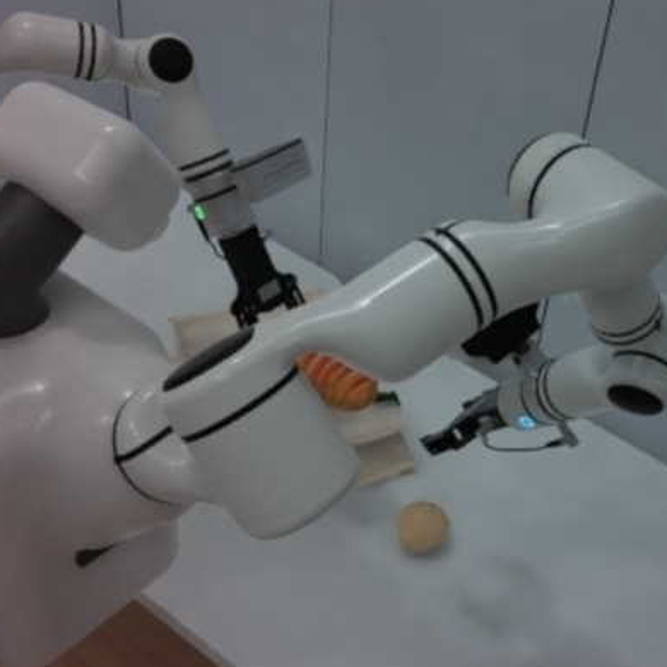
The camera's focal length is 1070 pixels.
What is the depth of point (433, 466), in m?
1.393
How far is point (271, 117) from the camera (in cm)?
160.4
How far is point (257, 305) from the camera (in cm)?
120.5
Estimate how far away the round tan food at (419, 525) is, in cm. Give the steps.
Actual size: about 6.2 cm
Endpoints: (396, 525), (449, 525)
Size in the image = 449 - 396 = 53 px
Depth = focal length * actual size / size in the image = 1070 * 6.2 / 53 = 125.2 cm
